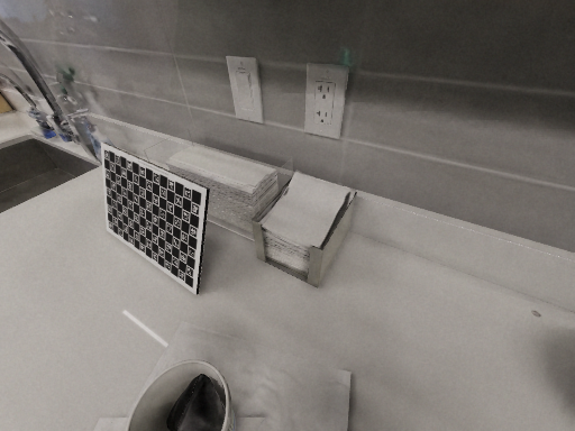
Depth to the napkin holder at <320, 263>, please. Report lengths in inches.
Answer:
15.1 inches
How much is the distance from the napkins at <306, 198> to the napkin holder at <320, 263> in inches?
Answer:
5.6 inches
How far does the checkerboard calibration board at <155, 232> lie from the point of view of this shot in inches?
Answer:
17.5 inches
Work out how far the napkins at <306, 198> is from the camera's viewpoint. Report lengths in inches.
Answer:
18.3 inches
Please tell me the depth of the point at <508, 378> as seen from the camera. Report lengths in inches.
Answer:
12.9 inches
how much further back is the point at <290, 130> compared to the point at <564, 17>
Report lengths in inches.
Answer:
9.5 inches
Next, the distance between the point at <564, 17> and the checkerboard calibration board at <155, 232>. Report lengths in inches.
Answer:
24.4 inches
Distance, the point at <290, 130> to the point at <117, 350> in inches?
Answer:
19.0 inches
